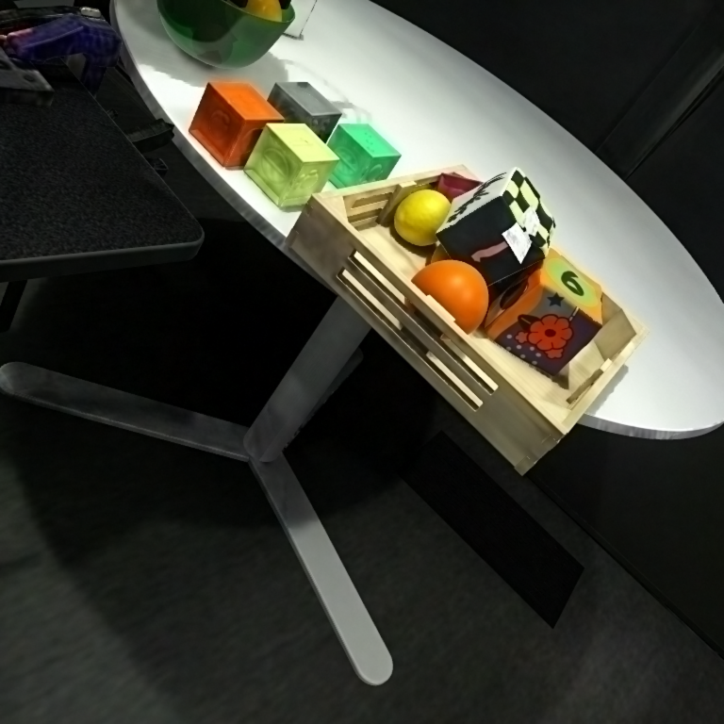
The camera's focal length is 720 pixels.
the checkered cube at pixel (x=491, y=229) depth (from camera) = 65.2 cm
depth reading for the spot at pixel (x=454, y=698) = 129.8 cm
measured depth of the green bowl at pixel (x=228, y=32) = 74.2 cm
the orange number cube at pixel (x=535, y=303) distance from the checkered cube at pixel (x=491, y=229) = 7.7 cm
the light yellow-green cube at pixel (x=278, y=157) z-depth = 65.3 cm
